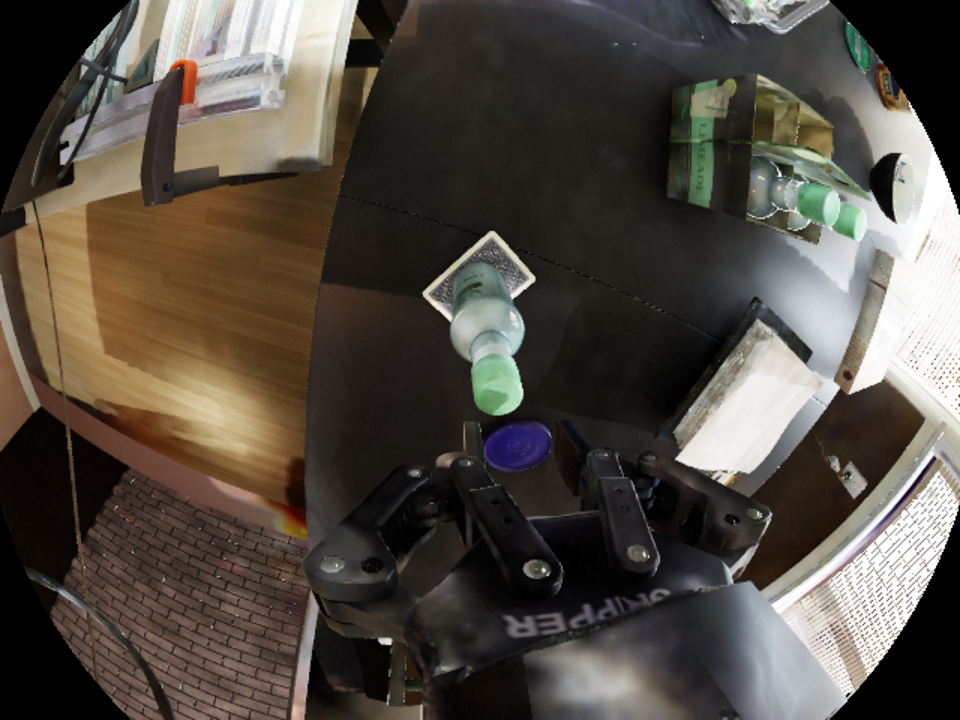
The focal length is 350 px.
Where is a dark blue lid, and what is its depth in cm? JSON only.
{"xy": [533, 443], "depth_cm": 42.1}
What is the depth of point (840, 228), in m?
0.14
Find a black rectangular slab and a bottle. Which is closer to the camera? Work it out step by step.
Black rectangular slab: at (777, 323), depth ≈ 31.3 cm
Bottle: at (480, 294), depth ≈ 22.8 cm
Compare the depths: 22.8 < 31.3
Closer to the camera: bottle
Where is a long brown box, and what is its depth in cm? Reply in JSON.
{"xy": [870, 333], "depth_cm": 33.3}
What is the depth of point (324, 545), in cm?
7.3
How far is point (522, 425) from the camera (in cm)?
40.0
